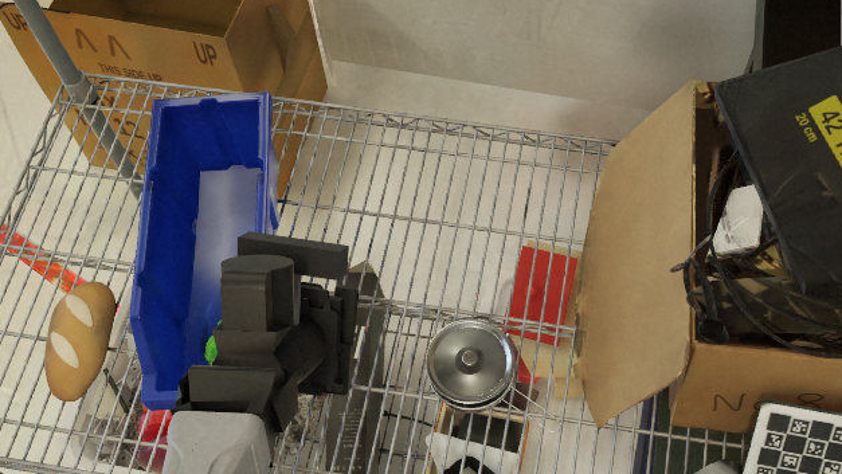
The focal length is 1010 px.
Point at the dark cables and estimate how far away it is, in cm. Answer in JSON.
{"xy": [727, 306], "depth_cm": 94.0}
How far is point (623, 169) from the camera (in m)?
1.202
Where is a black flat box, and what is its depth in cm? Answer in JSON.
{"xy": [790, 134], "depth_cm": 98.6}
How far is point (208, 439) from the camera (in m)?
0.691
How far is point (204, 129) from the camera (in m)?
1.192
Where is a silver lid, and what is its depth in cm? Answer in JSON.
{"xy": [458, 371], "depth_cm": 111.3}
